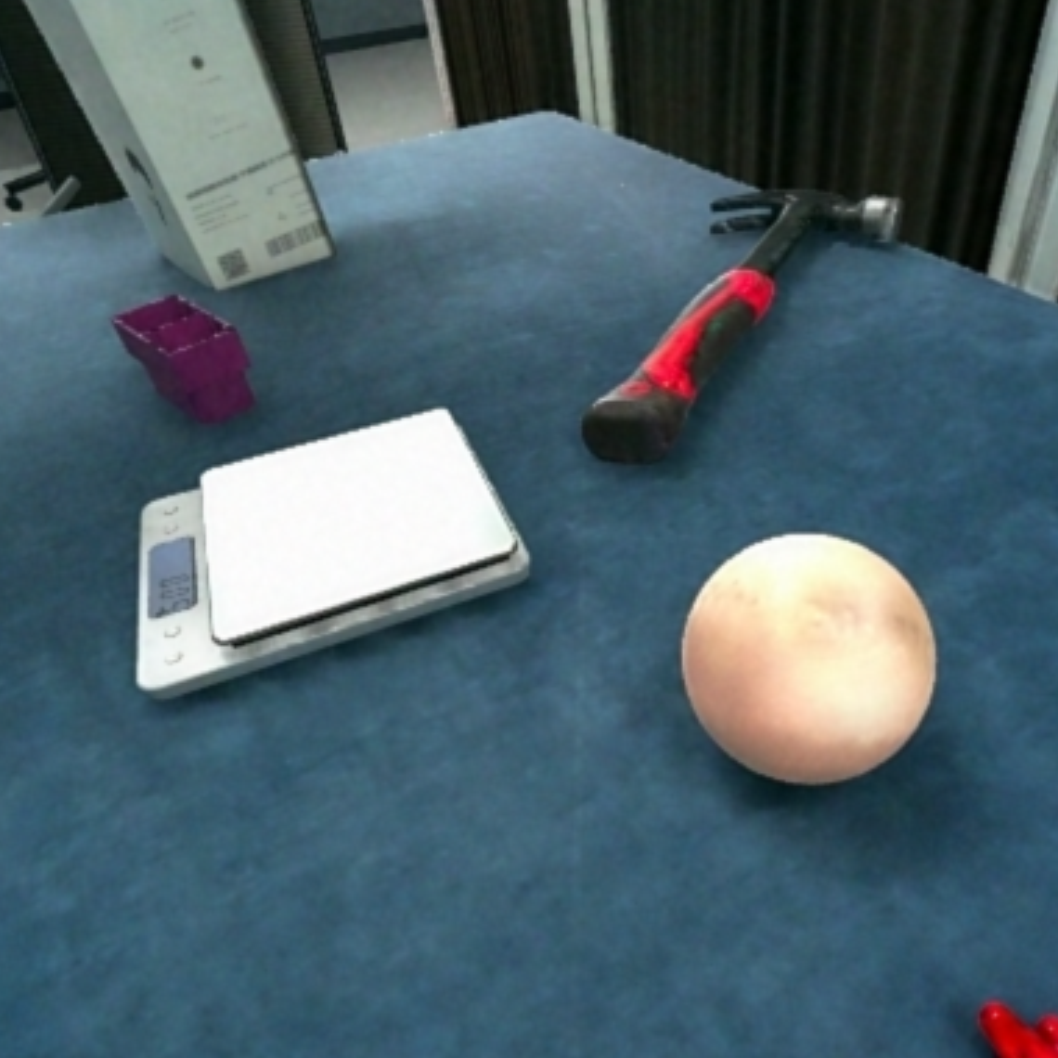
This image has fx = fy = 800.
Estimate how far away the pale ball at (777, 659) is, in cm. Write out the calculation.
Real size: about 6.0 cm
Opposite edges: (682, 659), (935, 659)
Apparent size = 935 - 682 = 253 px
Depth = focal length * real size / apparent size = 800 * 6.0 / 253 = 19.0 cm
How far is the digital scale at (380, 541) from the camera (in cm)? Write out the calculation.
Real size: about 12.2 cm
Opposite edges: (139, 601), (491, 484)
Apparent size = sqrt((491 - 139)^2 + (601 - 484)^2) = 371 px
Depth = focal length * real size / apparent size = 800 * 12.2 / 371 = 26.3 cm
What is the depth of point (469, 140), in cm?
69.1
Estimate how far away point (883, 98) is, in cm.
57.1
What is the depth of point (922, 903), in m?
0.188
